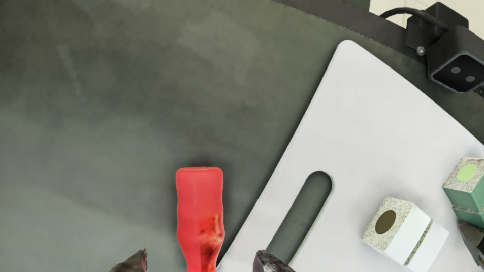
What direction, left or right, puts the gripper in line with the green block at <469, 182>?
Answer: right
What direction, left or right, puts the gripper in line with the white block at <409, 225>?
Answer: right
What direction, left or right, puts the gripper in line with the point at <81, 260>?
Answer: left
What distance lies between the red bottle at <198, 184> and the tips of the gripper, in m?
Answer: 0.045m
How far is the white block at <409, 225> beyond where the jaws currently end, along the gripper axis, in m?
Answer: 0.017m
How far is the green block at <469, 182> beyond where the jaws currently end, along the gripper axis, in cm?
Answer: 3.2cm
